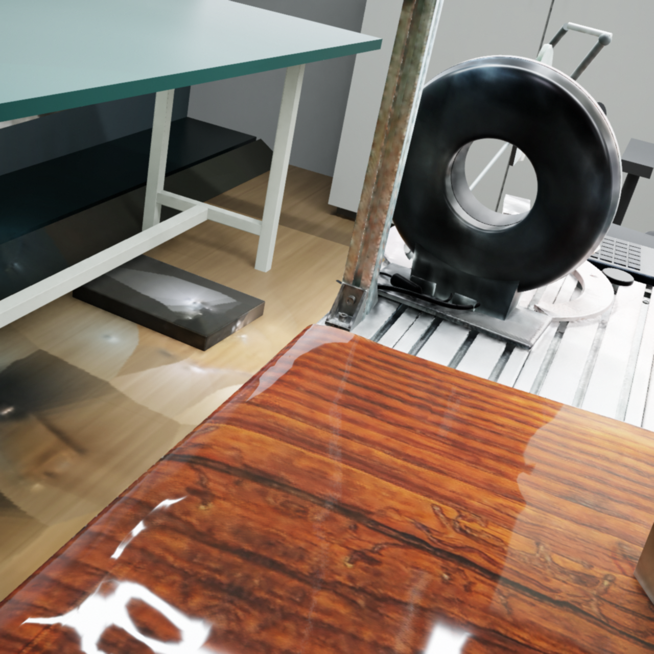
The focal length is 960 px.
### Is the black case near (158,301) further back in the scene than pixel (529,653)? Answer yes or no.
Yes

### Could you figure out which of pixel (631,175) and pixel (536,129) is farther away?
Pixel (631,175)

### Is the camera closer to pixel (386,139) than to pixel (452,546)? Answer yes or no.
No

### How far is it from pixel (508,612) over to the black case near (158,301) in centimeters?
199.7cm

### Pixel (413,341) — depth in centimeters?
95.0cm

